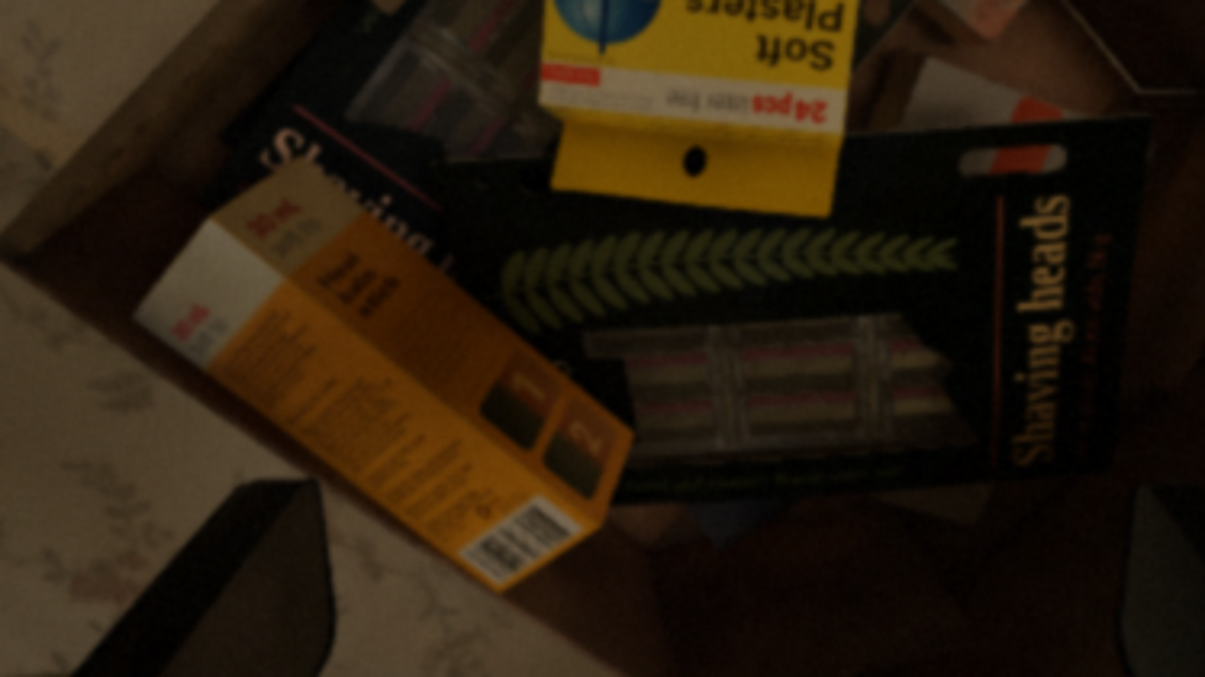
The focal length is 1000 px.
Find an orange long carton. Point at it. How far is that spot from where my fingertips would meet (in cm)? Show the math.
Where the fingertips would meet: at (723, 490), depth ≈ 12.0 cm
Orange long carton: at (310, 291), depth ≈ 26.1 cm
Forward = object depth − fingertip depth = 26.1 − 12.0 = 14.1 cm
Right of the fingertips ≈ -10.8 cm
Down from the fingertips ≈ -1.6 cm
Distance = √(forward² + right² + down²) = √(14.1² + (-10.8)² + (-1.6)²) = 17.8 cm
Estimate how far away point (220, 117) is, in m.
0.346
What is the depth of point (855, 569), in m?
0.383
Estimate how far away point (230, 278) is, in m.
0.261
